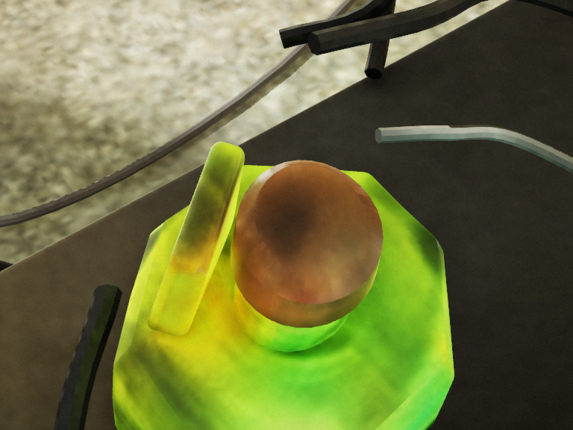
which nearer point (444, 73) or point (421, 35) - point (444, 73)
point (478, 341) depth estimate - 48.4 cm
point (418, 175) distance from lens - 52.0 cm
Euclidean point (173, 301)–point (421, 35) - 121.5 cm
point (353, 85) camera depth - 54.0 cm
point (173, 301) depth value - 39.2 cm
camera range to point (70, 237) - 49.5 cm
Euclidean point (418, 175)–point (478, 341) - 6.2 cm
